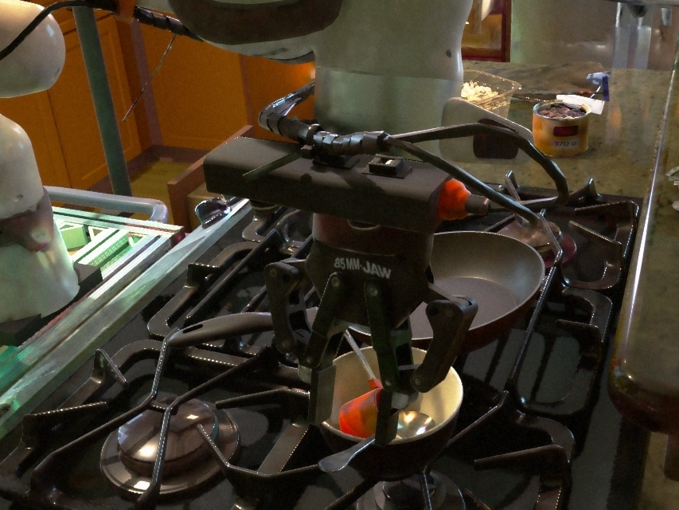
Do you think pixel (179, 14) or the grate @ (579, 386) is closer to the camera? Pixel (179, 14).
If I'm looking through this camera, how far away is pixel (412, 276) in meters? 0.503 m.
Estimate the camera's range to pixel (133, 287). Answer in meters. 1.106 m.
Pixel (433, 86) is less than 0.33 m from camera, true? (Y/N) N.
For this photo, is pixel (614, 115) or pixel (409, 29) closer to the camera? Pixel (409, 29).
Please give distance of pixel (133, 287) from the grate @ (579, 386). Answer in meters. 0.599 m.
